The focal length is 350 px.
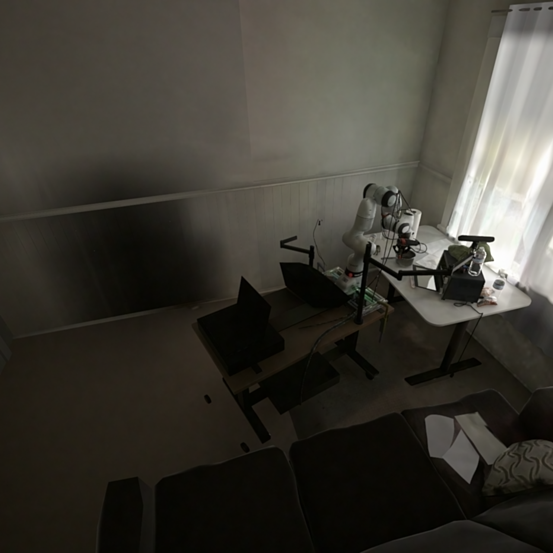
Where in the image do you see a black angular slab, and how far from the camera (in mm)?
(310, 287), 2359 mm

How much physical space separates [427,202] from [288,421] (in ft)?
7.859

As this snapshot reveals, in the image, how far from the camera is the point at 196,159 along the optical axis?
2899 millimetres

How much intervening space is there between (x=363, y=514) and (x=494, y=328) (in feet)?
6.469

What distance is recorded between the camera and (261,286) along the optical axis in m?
3.795

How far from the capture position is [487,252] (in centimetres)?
232.4

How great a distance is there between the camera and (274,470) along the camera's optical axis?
185.6 centimetres

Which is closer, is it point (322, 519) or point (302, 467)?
point (322, 519)

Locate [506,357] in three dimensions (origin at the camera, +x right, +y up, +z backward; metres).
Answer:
(1.841, -0.646, -2.843)

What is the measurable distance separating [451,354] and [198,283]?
2346mm

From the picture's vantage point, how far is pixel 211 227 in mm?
3267

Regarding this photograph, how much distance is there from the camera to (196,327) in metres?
2.242

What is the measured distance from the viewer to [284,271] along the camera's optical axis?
252.4cm

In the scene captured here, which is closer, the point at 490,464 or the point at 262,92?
the point at 490,464

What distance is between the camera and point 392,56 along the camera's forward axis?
9.337ft

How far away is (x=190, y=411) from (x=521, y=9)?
11.142ft

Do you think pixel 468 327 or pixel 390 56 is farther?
pixel 468 327

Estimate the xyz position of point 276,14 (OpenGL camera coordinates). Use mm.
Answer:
(-2, 1842, -2496)
